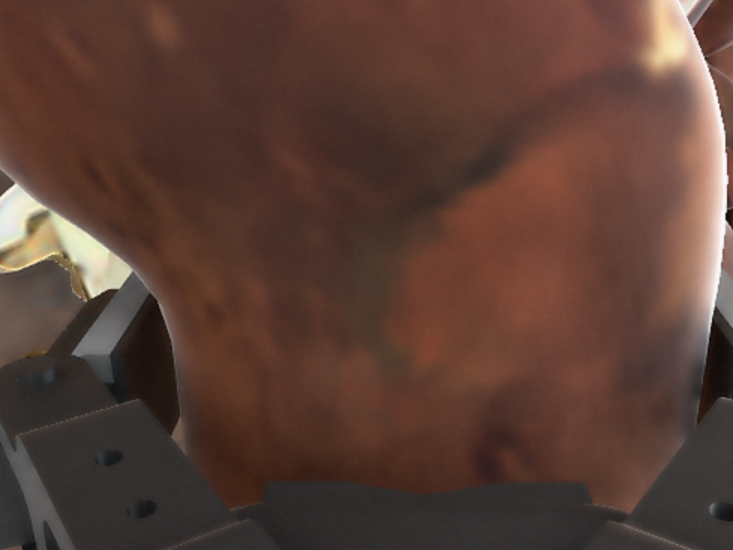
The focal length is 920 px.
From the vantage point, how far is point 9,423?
0.098 meters

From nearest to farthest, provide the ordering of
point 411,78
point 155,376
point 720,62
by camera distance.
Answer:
point 411,78 < point 155,376 < point 720,62

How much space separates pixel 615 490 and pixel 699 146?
0.042 m

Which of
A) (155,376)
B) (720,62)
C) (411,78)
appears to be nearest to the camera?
(411,78)

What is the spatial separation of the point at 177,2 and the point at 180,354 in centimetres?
4.6

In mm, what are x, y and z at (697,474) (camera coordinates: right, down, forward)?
(28, 17, 77)

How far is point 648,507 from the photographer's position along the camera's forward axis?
73 mm

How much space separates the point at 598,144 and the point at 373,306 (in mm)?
30

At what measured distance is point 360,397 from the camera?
104mm

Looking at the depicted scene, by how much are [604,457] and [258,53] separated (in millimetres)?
61

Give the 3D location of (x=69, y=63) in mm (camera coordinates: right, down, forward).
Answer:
(-31, -22, 95)

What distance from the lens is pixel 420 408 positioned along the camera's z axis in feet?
0.339

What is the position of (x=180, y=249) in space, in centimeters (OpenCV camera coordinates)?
(-2.2, -0.3, 10.6)

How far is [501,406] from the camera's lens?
0.104 m

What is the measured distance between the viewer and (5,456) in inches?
4.10

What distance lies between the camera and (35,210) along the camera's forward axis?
21.7 cm

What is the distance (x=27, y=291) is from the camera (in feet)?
0.759

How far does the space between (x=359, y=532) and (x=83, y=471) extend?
0.025 metres

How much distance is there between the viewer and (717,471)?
0.255 feet

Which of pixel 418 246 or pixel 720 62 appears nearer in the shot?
pixel 418 246

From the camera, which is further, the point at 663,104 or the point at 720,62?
the point at 720,62

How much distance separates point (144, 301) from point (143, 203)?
0.099 feet

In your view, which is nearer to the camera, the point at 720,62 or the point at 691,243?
the point at 691,243
